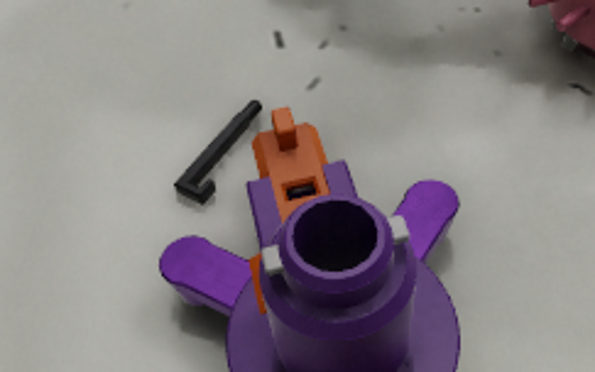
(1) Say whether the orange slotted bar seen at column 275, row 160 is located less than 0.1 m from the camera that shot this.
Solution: No.
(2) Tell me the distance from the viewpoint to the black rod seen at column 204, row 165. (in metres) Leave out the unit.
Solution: 0.306
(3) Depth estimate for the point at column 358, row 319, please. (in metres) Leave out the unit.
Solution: 0.181
